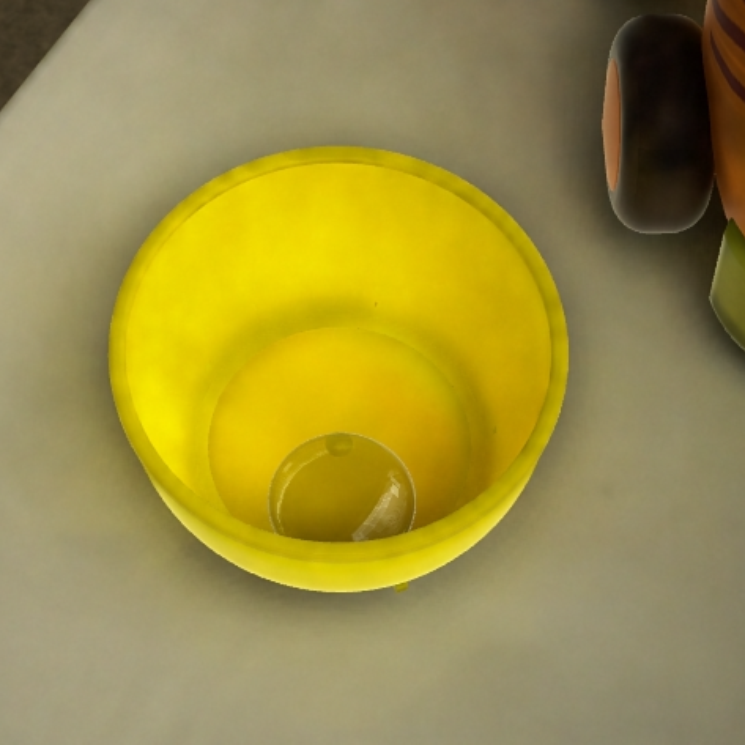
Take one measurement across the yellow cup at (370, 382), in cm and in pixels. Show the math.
Real size ~ 5.9 cm
Edge pixels: (131, 263), (535, 464)
Size in pixels = sqrt((535 - 131)**2 + (464 - 263)**2) = 451 px
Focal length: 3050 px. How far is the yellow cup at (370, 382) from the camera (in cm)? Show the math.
Distance = focal length * real size / size in pixels = 3050 * 5.9 / 451 = 39.9 cm
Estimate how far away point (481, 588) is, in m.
0.411
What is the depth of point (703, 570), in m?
0.410
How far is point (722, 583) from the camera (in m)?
0.409
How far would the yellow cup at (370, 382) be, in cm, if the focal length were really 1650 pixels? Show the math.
Distance = focal length * real size / size in pixels = 1650 * 5.9 / 451 = 21.6 cm
